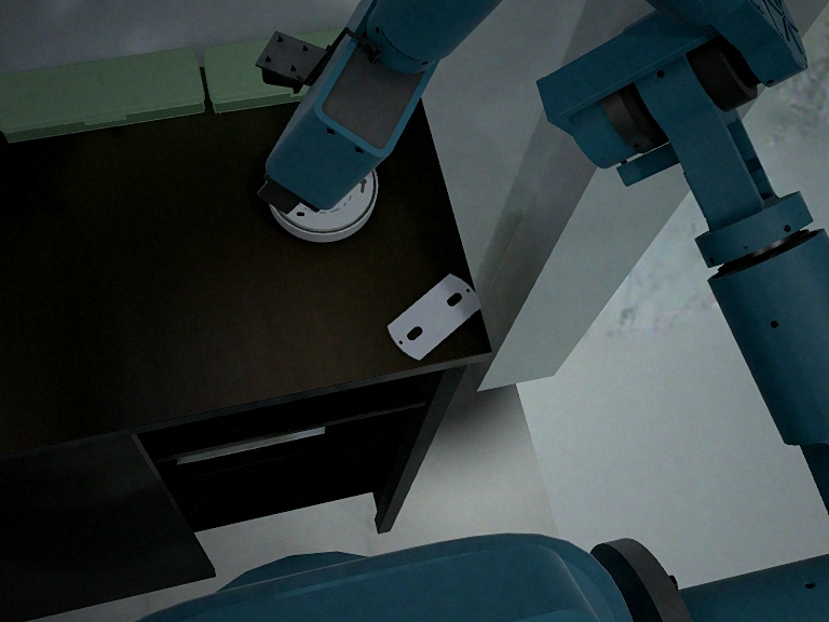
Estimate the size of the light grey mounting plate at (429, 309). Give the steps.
Actual size ≈ 8.9 cm
Edge pixels: (398, 347), (469, 286)
Apparent size = √((469 - 398)² + (347 - 286)²) = 94 px
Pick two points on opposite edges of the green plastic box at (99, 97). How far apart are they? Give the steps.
Actual size ≈ 6.3 cm
Edge pixels: (94, 60), (104, 128)
Apparent size = √((104 - 94)² + (128 - 60)²) = 69 px
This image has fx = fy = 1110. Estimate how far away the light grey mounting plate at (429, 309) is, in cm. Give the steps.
Depth = focal length × actual size / apparent size = 1110 × 8.9 / 94 = 105.1 cm
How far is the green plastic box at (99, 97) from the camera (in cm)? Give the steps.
Depth = focal length × actual size / apparent size = 1110 × 6.3 / 69 = 101.3 cm
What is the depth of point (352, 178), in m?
0.591
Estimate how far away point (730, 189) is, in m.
0.716
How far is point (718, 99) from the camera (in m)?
0.707
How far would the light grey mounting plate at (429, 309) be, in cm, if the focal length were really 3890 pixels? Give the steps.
Depth = focal length × actual size / apparent size = 3890 × 8.9 / 94 = 368.3 cm
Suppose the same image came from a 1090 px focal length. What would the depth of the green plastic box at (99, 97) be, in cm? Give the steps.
Depth = focal length × actual size / apparent size = 1090 × 6.3 / 69 = 99.5 cm
